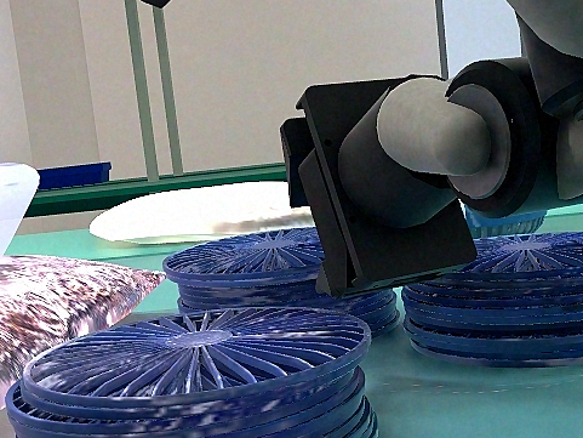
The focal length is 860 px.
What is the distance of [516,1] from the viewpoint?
197mm

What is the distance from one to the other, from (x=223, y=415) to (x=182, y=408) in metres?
0.014

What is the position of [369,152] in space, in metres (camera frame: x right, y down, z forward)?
(0.034, -0.029, 0.380)

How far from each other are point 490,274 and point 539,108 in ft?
0.569

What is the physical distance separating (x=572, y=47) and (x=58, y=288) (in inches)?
16.45

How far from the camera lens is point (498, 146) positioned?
0.301m

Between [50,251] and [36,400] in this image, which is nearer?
[36,400]

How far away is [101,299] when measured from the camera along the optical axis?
585 millimetres

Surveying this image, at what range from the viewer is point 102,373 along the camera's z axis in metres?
0.334

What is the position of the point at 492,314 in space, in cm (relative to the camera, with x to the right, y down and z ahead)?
(10.3, 4.9, 44.0)

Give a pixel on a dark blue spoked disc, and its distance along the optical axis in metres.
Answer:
(115, 363), 0.338 metres

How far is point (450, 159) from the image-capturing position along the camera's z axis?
306 mm

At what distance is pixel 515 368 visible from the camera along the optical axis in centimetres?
44.2

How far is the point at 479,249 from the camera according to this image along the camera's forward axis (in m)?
0.524

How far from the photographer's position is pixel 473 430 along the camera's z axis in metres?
0.361

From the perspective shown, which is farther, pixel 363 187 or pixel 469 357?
pixel 469 357

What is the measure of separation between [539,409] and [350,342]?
97 millimetres

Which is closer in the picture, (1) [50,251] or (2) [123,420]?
(2) [123,420]

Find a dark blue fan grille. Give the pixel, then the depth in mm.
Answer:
[495, 251], 507 mm
